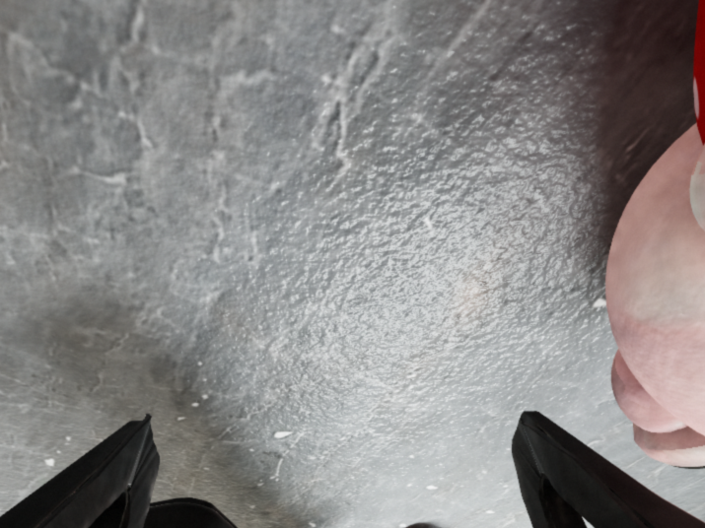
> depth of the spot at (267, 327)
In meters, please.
~0.159 meters
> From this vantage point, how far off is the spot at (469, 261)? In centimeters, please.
~14.7 centimeters
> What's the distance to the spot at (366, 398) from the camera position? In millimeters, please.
~188 millimeters
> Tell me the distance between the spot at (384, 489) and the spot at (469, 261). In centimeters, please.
~16.7 centimeters
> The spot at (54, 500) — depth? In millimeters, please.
~65 millimeters
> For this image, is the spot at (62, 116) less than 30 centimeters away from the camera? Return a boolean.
True
